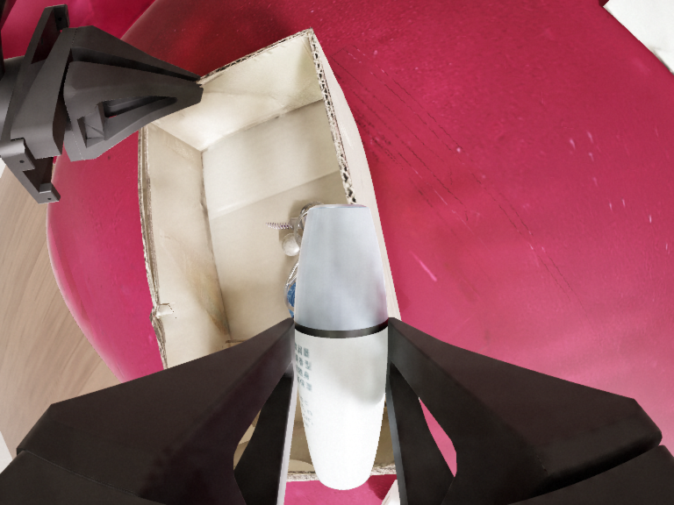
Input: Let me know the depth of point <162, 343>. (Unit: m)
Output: Roughly 0.155 meters.
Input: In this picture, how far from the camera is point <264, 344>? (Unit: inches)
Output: It's about 2.5 inches away.
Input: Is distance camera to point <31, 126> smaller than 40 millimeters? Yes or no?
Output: No.
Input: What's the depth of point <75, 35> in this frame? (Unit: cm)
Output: Approximately 10.4 centimeters.
